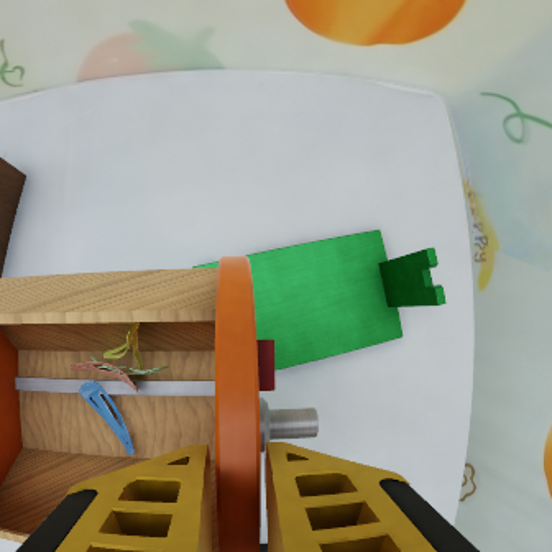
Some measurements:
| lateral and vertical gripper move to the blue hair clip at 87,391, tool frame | 8 cm to the left and 4 cm down |
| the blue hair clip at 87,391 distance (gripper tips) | 12 cm |
